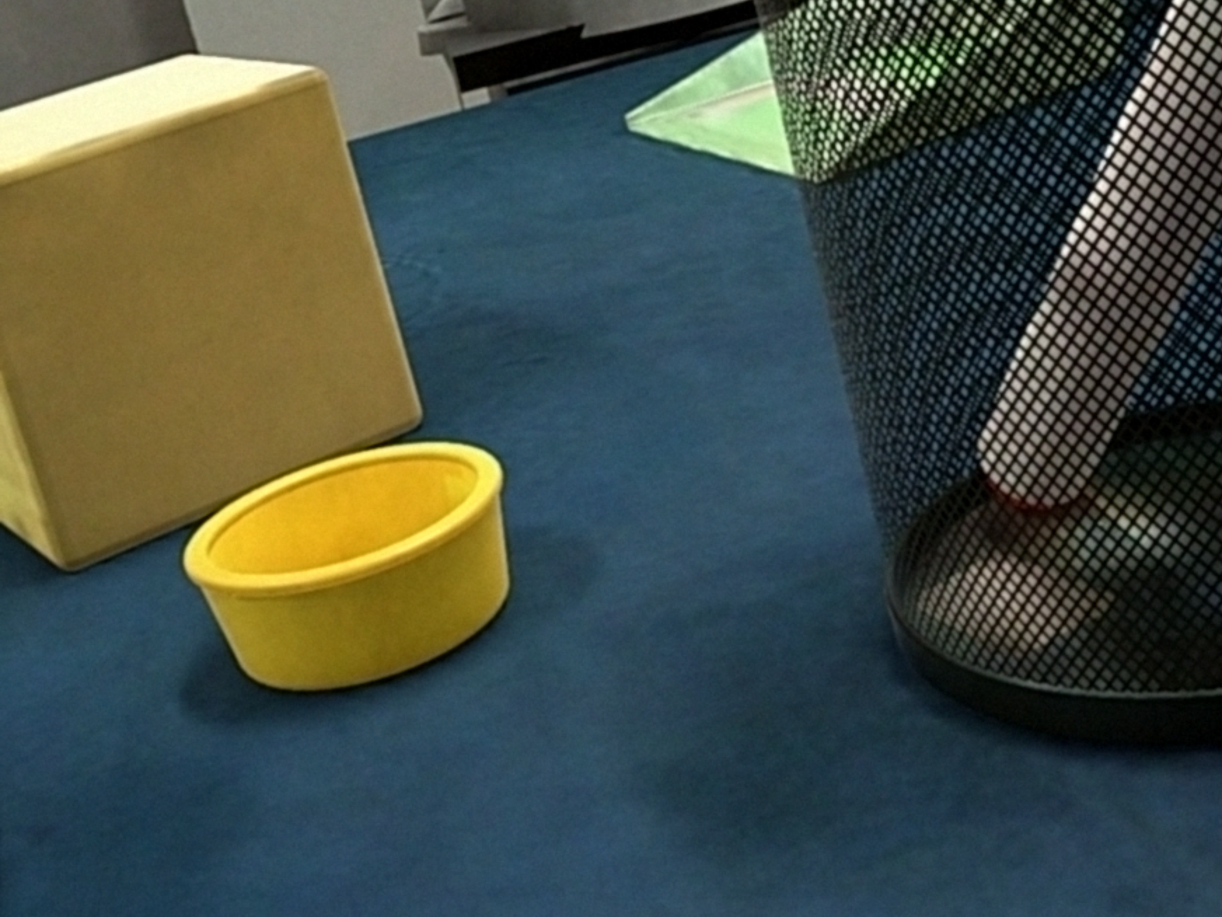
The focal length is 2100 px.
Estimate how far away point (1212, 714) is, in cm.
23.0
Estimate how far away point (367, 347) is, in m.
0.388
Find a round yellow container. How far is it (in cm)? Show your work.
Pixel: (411, 555)
Edge pixels: (215, 615), (501, 520)
Size in the image = √((501 − 215)² + (615 − 520)²) = 301 px
Real size ≈ 4.2 cm
Depth = focal length × real size / size in the image = 2100 × 4.2 / 301 = 29.3 cm
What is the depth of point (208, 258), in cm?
36.9
